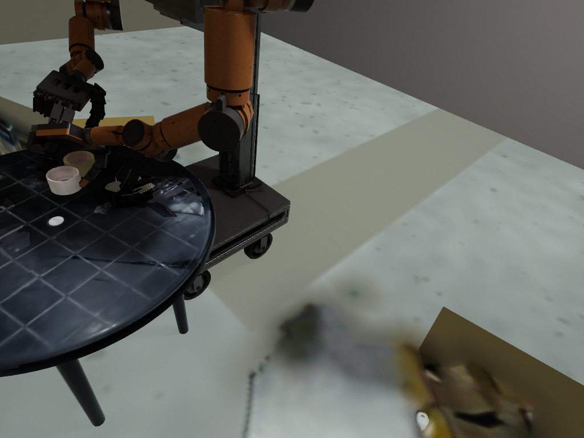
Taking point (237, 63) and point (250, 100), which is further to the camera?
point (250, 100)

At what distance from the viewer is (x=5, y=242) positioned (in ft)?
3.241

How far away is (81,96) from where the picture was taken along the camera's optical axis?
3.778 feet

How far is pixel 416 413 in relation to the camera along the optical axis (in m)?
1.433

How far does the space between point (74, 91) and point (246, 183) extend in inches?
31.84

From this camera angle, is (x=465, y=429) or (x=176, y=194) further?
(x=465, y=429)

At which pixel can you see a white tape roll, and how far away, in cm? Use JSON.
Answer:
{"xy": [58, 187], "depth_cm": 104.5}

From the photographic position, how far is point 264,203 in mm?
1698

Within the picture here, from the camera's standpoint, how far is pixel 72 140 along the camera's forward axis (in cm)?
98.7

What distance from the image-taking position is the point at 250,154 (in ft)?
5.589

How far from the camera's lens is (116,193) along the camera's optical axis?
1102 millimetres

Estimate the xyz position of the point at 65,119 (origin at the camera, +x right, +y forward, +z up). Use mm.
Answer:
(-688, 1101, 303)

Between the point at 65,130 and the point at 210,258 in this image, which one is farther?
the point at 210,258

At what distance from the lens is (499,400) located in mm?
1523

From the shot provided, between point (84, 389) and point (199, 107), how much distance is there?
93.5cm

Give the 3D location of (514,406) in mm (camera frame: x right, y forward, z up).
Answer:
(931, 1512, -783)

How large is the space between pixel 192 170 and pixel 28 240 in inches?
35.77

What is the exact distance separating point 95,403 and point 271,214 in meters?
0.966
